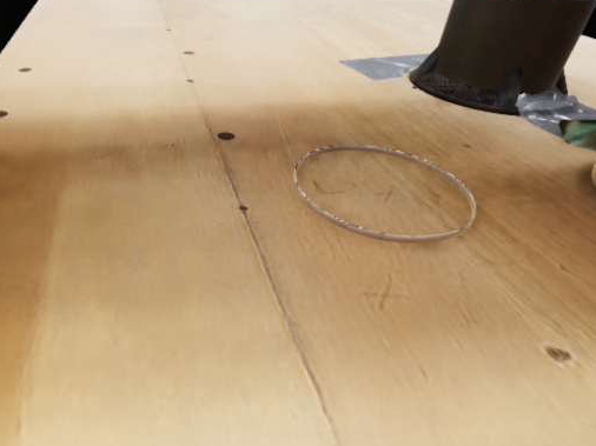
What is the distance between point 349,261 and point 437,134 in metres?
0.140

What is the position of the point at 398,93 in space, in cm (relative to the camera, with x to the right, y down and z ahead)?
(6.6, -9.2, 33.0)

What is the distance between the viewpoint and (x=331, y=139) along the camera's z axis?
25.4cm

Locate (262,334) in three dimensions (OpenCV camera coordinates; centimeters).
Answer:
(-1.2, 3.4, 13.5)

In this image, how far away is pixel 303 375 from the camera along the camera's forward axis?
0.417 ft

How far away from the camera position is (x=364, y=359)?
5.36 inches

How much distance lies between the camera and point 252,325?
13.8 cm

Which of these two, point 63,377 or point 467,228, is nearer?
point 63,377

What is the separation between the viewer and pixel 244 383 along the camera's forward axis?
12.1 cm

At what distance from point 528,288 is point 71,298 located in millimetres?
156

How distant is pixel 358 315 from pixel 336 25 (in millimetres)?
421

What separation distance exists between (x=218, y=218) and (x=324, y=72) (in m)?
0.215

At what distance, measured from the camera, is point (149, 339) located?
125 mm

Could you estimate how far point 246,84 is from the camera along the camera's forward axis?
311 mm

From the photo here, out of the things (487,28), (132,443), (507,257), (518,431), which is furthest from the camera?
(487,28)

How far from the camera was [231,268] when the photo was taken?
0.156 metres

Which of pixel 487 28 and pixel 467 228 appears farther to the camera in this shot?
pixel 487 28
